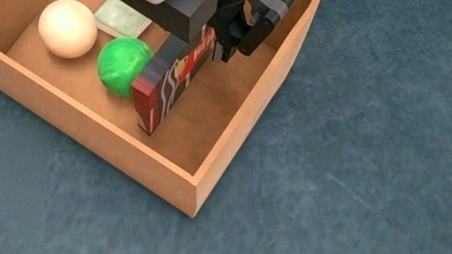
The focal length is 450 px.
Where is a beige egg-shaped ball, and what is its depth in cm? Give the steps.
Position in the image: (62, 30)
Edge pixels: (38, 28), (97, 28)
Size in the image = 97 − 38 = 59 px
Actual size ≈ 6.2 cm
Depth = focal length × actual size ÷ size in the image = 450 × 6.2 ÷ 59 = 47.3 cm
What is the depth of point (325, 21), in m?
0.543
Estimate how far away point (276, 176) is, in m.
0.481
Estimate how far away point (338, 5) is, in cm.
55.0
